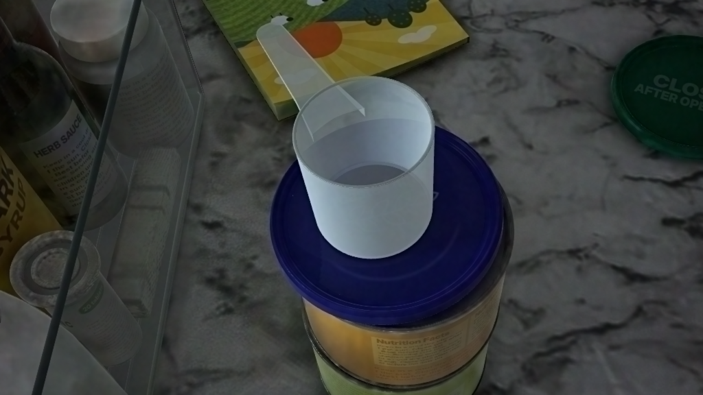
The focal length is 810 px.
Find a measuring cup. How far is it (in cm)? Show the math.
Position in the image: (379, 134)
Endpoints: (294, 150), (428, 107)
Size in the image = sqrt((428 - 294)^2 + (150 - 107)^2) = 141 px
Actual size: about 4.7 cm
Depth = focal length * actual size / size in the image = 810 * 4.7 / 141 = 27.0 cm
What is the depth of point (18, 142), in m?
0.372
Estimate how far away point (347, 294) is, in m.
0.284
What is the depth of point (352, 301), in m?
0.282
